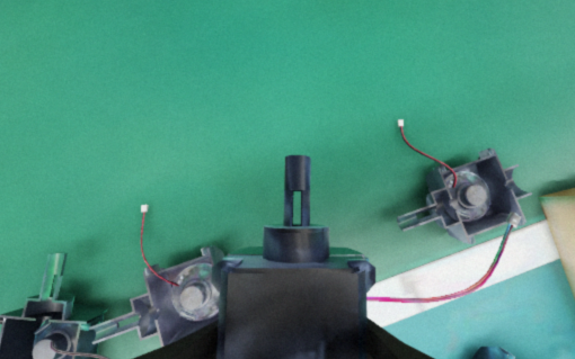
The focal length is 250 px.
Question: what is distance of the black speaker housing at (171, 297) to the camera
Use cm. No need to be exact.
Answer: Depth: 23 cm.

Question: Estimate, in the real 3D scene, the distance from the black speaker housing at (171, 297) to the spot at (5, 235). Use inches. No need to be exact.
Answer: Looks like 7 in.

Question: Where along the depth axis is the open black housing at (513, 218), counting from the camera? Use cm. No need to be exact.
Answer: It's 12 cm away.

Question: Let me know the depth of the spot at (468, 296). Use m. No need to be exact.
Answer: Close to 0.21 m.

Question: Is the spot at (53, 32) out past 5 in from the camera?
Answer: yes

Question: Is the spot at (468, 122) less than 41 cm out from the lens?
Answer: yes

